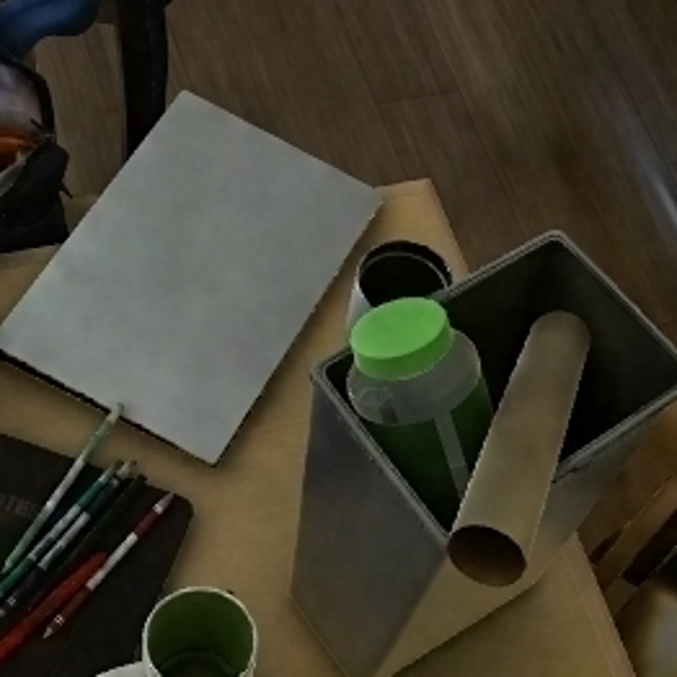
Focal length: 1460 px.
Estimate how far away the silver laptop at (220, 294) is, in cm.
137.6
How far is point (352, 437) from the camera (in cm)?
92.6
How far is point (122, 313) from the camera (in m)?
1.326
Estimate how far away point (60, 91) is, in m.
2.449
